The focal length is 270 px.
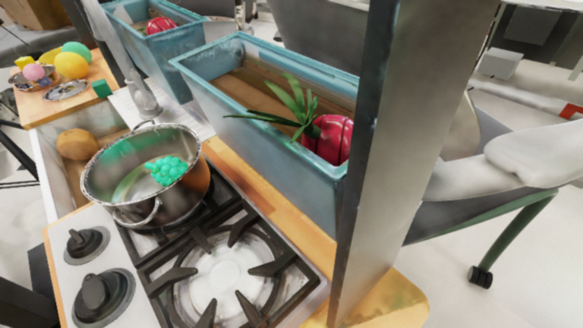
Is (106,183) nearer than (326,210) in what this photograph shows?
No

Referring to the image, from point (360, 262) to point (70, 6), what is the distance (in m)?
1.010

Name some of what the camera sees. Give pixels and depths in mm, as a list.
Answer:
- stove knob (96, 293): 259 mm
- small silver pot (52, 74): 665 mm
- red round vegetable toy (331, 137): 202 mm

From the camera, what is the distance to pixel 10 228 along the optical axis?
1094 mm

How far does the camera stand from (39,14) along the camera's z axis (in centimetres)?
117.4

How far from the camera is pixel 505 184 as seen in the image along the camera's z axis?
0.268 m

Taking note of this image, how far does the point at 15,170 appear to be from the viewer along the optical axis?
4.427 feet

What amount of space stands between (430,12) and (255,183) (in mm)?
334

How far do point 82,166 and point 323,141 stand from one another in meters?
0.612

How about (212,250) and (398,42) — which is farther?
(212,250)

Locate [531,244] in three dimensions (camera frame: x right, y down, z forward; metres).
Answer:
(0.777, 0.262, 0.874)

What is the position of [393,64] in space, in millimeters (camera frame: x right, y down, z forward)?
(29, -28, 77)

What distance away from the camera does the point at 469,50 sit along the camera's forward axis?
11.2 cm

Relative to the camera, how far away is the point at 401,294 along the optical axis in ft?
0.884

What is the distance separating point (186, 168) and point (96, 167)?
0.313ft

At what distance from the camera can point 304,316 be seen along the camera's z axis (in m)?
0.257

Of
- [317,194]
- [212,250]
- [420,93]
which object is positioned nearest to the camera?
[420,93]

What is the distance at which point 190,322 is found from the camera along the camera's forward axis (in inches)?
9.91
